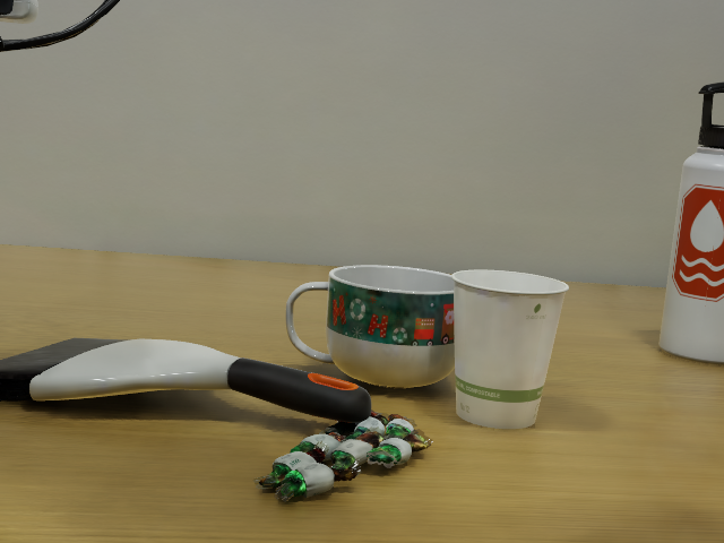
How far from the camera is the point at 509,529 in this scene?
1.854 ft

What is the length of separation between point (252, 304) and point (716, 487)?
22.75 inches

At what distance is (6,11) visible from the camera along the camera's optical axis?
68.1 centimetres

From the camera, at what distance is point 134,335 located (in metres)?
0.927

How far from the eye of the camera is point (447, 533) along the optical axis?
554mm

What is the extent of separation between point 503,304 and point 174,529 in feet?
0.973

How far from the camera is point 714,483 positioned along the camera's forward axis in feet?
2.185

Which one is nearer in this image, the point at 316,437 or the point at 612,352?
the point at 316,437

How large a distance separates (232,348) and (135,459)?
29.0 cm

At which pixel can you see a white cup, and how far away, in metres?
(508, 337), 0.721 metres

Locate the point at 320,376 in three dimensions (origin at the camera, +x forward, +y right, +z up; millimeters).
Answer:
(703, -29, -74)

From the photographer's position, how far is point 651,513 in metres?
0.607

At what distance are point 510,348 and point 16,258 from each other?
2.523ft

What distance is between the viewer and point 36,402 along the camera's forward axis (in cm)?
71.7

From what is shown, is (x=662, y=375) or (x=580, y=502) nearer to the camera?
(x=580, y=502)

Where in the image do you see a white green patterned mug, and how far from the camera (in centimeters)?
[403, 345], 78.4 centimeters

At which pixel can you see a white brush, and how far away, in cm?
(302, 390), 68.4 cm

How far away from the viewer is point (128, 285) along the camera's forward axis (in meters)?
1.150

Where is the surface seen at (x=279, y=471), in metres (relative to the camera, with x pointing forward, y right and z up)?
(0.600, -0.049, -0.120)

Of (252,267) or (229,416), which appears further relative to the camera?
(252,267)
